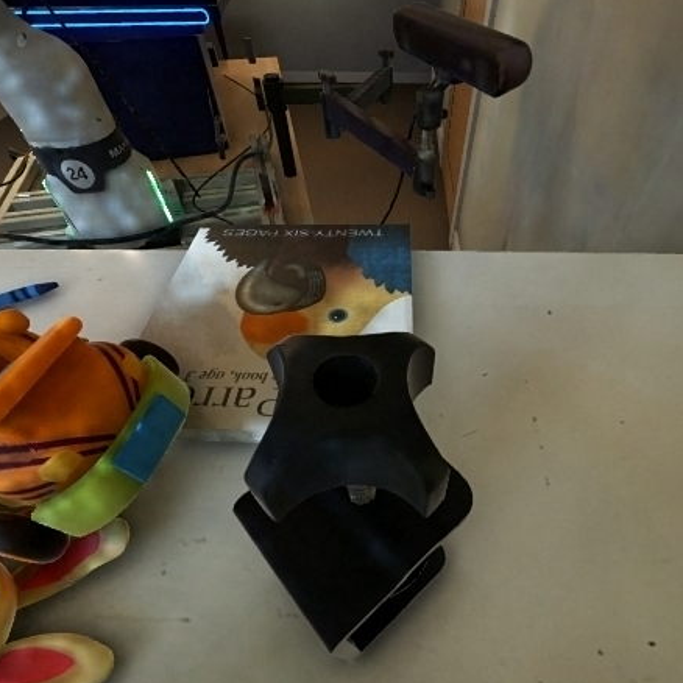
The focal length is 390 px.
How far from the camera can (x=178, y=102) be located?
0.954 metres

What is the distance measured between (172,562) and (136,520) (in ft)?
0.094

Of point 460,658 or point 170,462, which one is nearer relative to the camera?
point 460,658

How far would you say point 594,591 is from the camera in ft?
0.430

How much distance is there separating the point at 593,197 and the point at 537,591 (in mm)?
726

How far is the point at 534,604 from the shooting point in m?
0.131

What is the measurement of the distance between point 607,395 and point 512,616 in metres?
0.131

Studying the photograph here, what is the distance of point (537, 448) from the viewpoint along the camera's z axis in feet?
0.587

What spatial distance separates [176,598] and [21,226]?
2.789ft

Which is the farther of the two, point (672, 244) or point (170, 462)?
point (672, 244)

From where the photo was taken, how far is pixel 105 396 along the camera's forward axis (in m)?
0.148

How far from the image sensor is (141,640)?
0.466ft

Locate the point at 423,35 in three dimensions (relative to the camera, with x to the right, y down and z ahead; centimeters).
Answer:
(8.1, -27.6, 40.3)

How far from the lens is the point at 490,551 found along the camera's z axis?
0.147 meters

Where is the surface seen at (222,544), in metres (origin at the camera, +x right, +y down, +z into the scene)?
(-0.051, 0.090, 0.164)

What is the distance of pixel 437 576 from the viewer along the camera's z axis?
14.3cm

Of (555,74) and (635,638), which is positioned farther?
(555,74)
